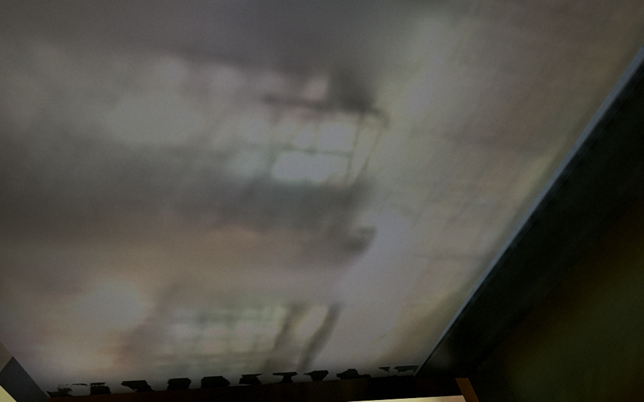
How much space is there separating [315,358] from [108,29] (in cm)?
51.7

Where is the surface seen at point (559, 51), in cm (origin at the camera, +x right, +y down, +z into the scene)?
(20.7, -13.1, 24.4)

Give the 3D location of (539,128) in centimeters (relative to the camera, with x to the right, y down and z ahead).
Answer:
(22.3, -7.4, 28.5)

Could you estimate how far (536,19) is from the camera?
0.744ft

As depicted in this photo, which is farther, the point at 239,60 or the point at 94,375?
the point at 94,375

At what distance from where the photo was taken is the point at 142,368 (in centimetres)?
44.2

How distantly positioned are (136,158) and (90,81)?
6.6cm

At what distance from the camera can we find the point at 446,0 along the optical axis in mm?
212

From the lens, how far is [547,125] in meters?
0.285

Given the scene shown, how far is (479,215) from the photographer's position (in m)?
0.344

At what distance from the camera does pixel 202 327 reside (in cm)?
40.2

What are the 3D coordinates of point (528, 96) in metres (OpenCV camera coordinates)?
(0.195, -0.099, 0.264)

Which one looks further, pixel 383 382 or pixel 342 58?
pixel 383 382

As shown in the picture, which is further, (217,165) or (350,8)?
(217,165)

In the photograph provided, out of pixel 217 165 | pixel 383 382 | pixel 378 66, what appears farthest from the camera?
pixel 383 382

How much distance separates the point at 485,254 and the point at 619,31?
0.874 feet

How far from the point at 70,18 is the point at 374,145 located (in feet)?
0.812

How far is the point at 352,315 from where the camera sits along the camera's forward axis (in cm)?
43.2

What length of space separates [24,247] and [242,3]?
1.070ft

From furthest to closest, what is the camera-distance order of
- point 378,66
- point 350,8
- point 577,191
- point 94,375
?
point 94,375 → point 577,191 → point 378,66 → point 350,8

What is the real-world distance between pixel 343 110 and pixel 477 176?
0.173m

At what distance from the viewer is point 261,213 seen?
0.991 feet

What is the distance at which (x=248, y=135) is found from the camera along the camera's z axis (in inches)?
9.91
